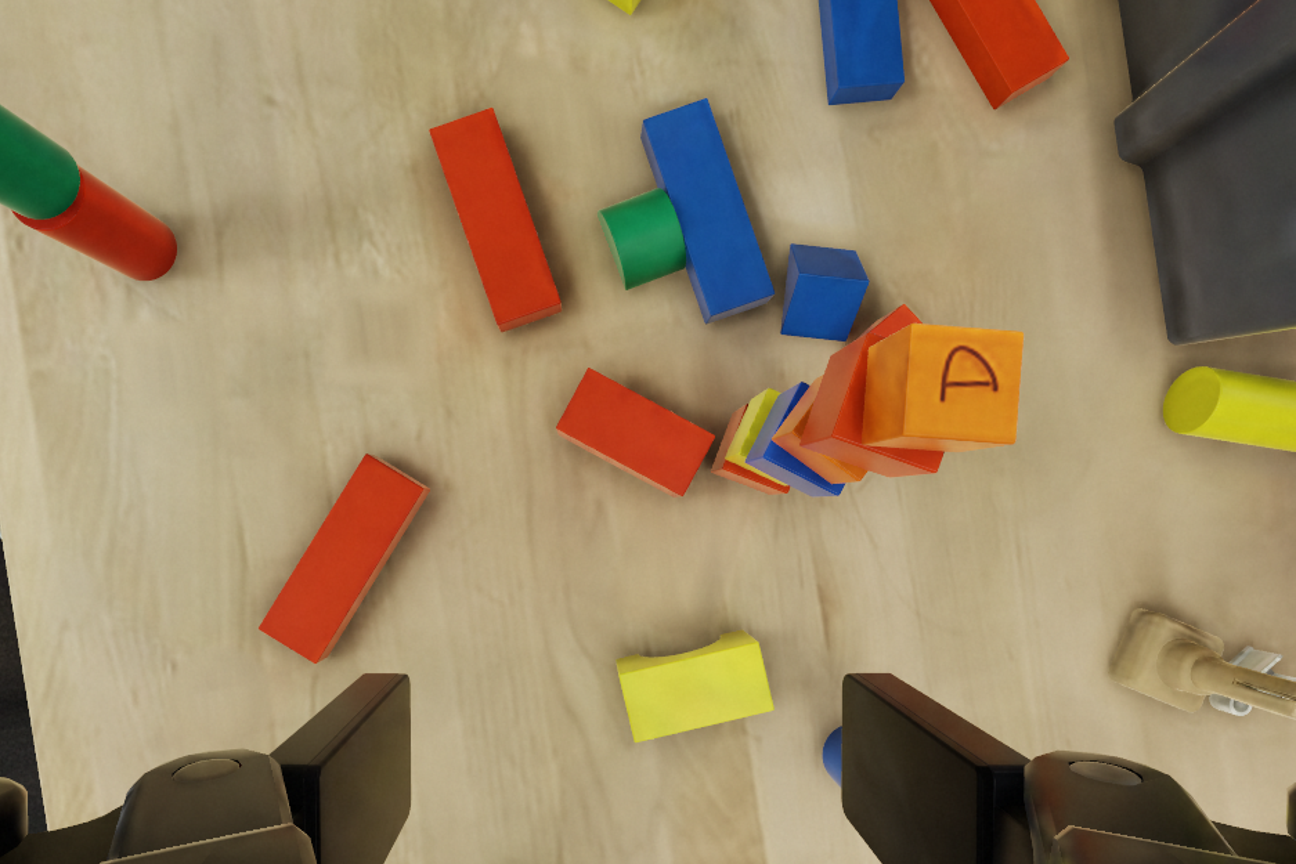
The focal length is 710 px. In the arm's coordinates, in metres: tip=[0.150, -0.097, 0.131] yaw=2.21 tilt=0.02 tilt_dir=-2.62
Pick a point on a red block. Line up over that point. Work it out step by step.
Red block: at (973, 4)
Going straight down, the gripper lands at: (599, 584)
Error right in the image ≈ 0.161 m
Error up in the image ≈ 0.254 m
Image right, in the arm's axes = (cos(yaw), sin(yaw)) = (cos(2.21), sin(2.21)) = (-0.597, 0.803)
Image up, in the arm's axes = (-sin(yaw), cos(yaw)) = (-0.803, -0.597)
Move = error right × image right + error up × image up = 0.161 × (-0.597, 0.803) + 0.254 × (-0.803, -0.597) = (-0.300, -0.022) m
Target = tip + move = (0.150, -0.097) + (-0.300, -0.022) = (-0.150, -0.119) m
Distance to move = √((-0.300)² + (-0.022)²) = 0.301 m
Lined up before moving (within 0.02 m)? 0.301 ≥ 0.02, so no
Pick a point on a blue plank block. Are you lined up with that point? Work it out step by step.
Blue plank block: at (726, 281)
Going straight down, the gripper lands at: (599, 584)
Error right in the image ≈ 0.055 m
Error up in the image ≈ 0.134 m
Image right, in the arm's axes = (cos(yaw), sin(yaw)) = (cos(2.21), sin(2.21)) = (-0.597, 0.803)
Image up, in the arm's axes = (-sin(yaw), cos(yaw)) = (-0.803, -0.597)
Move = error right × image right + error up × image up = 0.055 × (-0.597, 0.803) + 0.134 × (-0.803, -0.597) = (-0.140, -0.036) m
Target = tip + move = (0.150, -0.097) + (-0.140, -0.036) = (0.010, -0.133) m
Distance to move = √((-0.140)² + (-0.036)²) = 0.145 m
Lined up (within 0.02 m)? 0.145 ≥ 0.02, so no
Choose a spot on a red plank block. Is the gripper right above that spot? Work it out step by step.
Red plank block: at (486, 173)
Going straight down, the gripper lands at: (599, 584)
Error right in the image ≈ -0.050 m
Error up in the image ≈ 0.181 m
Image right, in the arm's axes = (cos(yaw), sin(yaw)) = (cos(2.21), sin(2.21)) = (-0.597, 0.803)
Image up, in the arm's axes = (-sin(yaw), cos(yaw)) = (-0.803, -0.597)
Move = error right × image right + error up × image up = -0.050 × (-0.597, 0.803) + 0.181 × (-0.803, -0.597) = (-0.115, -0.148) m
Target = tip + move = (0.150, -0.097) + (-0.115, -0.148) = (0.035, -0.245) m
Distance to move = √((-0.115)² + (-0.148)²) = 0.187 m
Lined up (within 0.02 m)? 0.187 ≥ 0.02, so no
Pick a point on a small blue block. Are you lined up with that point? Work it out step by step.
Small blue block: at (833, 299)
Going straight down, the gripper lands at: (599, 584)
Error right in the image ≈ 0.101 m
Error up in the image ≈ 0.126 m
Image right, in the arm's axes = (cos(yaw), sin(yaw)) = (cos(2.21), sin(2.21)) = (-0.597, 0.803)
Image up, in the arm's axes = (-sin(yaw), cos(yaw)) = (-0.803, -0.597)
Move = error right × image right + error up × image up = 0.101 × (-0.597, 0.803) + 0.126 × (-0.803, -0.597) = (-0.161, 0.006) m
Target = tip + move = (0.150, -0.097) + (-0.161, 0.006) = (-0.011, -0.091) m
Distance to move = √((-0.161)² + 0.006²) = 0.161 m
Lined up (within 0.02 m)? 0.161 ≥ 0.02, so no
